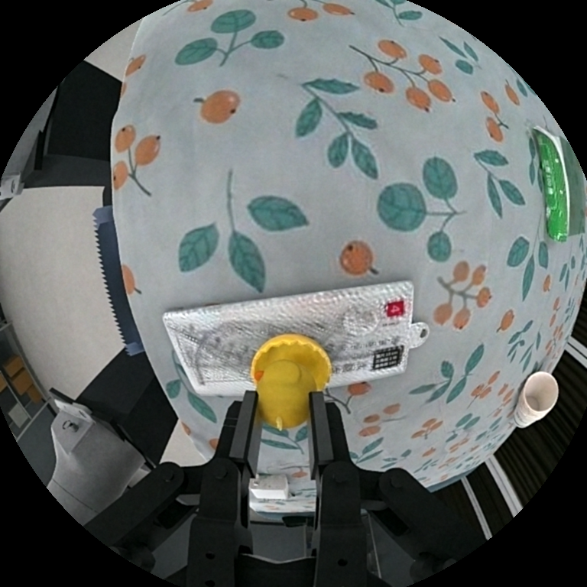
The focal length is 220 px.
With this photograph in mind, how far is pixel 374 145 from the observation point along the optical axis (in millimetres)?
99

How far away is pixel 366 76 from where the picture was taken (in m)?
0.081

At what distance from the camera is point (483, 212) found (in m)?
0.110

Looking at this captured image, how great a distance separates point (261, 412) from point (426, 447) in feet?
1.001

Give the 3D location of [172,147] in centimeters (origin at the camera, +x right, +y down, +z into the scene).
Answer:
(-7.3, -8.8, 9.5)

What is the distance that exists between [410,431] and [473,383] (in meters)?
0.093

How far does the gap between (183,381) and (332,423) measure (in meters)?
0.135

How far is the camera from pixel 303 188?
11.0cm

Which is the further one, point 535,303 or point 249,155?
point 535,303

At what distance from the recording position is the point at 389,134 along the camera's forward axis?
9.6cm

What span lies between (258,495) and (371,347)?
275mm

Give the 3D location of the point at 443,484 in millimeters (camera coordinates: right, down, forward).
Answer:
(462, 589, 360)

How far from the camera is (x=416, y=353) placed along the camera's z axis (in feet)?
0.494

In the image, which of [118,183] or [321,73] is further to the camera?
[118,183]

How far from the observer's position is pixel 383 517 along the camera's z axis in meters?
0.043

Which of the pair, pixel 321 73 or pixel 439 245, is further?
pixel 439 245

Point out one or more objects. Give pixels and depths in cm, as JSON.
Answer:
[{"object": "white charger plug", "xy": [268, 491], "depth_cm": 19.7}, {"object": "small round yellow toy chick", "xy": [275, 408], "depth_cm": 8.1}]

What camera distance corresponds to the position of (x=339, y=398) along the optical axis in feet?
0.544
